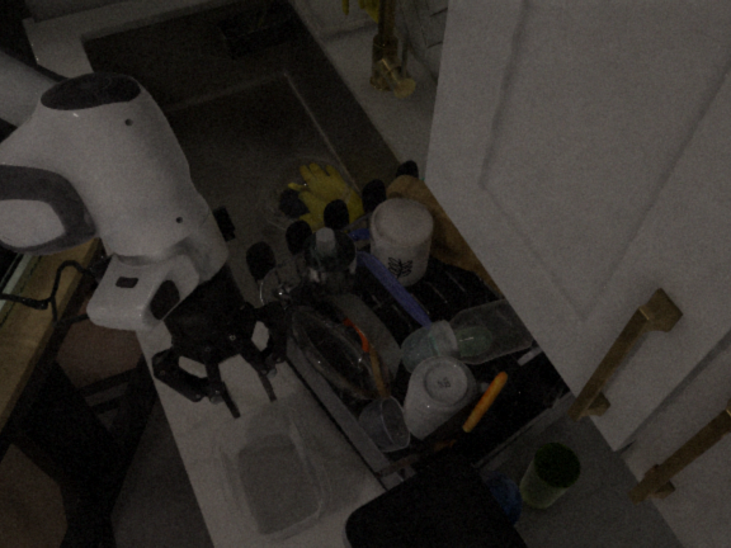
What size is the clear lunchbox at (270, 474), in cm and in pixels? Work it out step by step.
Real span ~ 15.7 cm
Edge pixels: (247, 411), (294, 536)
Span in the image = sqrt((294 - 247)**2 + (536 - 411)**2) = 134 px
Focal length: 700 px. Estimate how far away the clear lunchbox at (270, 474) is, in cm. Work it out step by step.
Distance = focal length * real span / span in the image = 700 * 15.7 / 134 = 82.0 cm
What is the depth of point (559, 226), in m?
0.48
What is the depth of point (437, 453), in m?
0.82
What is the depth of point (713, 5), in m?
0.30
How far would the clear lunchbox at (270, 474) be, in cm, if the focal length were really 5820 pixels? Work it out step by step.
Distance = focal length * real span / span in the image = 5820 * 15.7 / 134 = 681.9 cm
